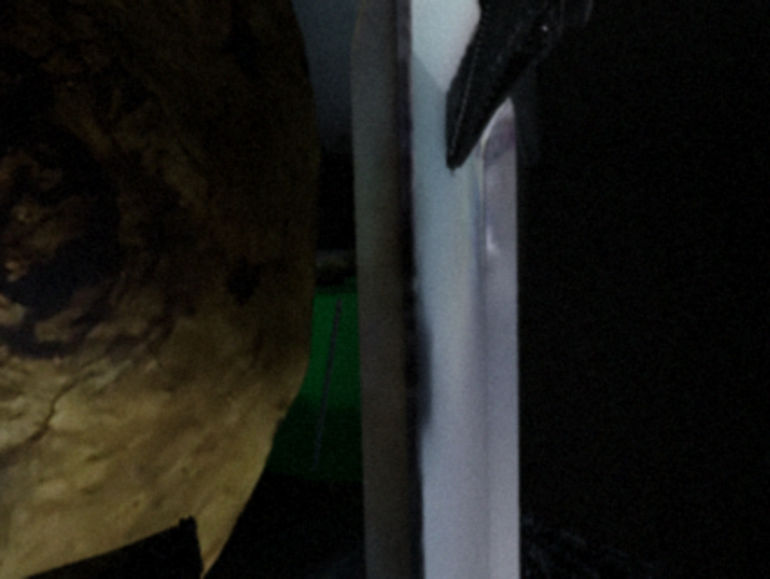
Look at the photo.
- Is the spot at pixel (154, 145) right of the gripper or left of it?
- left
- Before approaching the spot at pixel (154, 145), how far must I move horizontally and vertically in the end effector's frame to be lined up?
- left by 5.6 inches and up by 5.8 inches
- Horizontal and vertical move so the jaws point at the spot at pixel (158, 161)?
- left by 5.6 inches and up by 5.4 inches
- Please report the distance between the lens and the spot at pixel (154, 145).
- 13.6 inches
